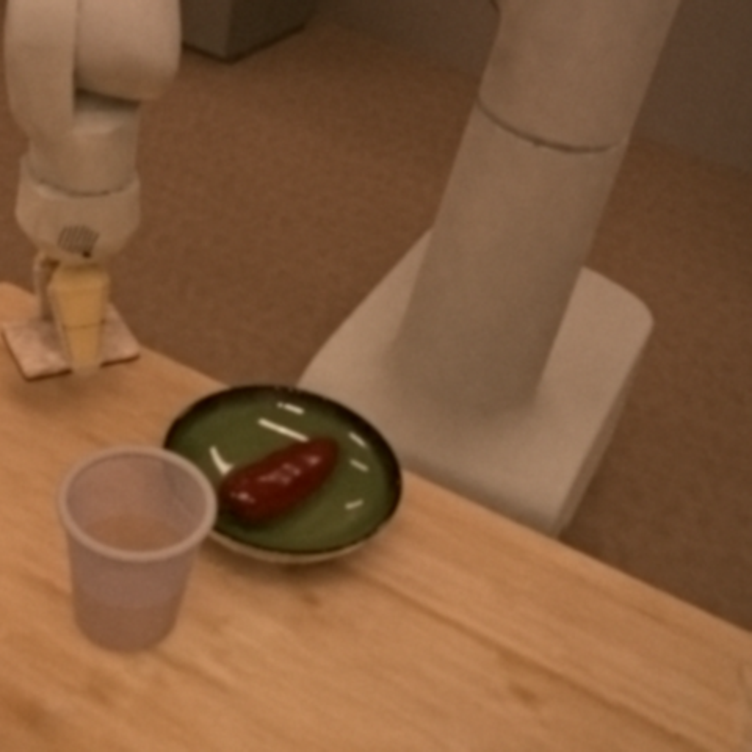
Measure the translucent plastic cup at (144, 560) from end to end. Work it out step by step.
Real size ≈ 14.4 cm
Opposite edges: (126, 444), (158, 643)
Size in the image = √((158 − 126)² + (643 − 444)²) = 202 px
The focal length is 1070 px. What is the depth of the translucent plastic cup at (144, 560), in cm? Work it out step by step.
Distance = focal length × real size / size in the image = 1070 × 14.4 / 202 = 76.3 cm
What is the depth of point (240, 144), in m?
2.365
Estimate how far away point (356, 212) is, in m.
2.202
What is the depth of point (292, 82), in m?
2.669
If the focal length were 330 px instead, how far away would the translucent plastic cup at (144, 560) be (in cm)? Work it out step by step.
Distance = focal length × real size / size in the image = 330 × 14.4 / 202 = 23.5 cm
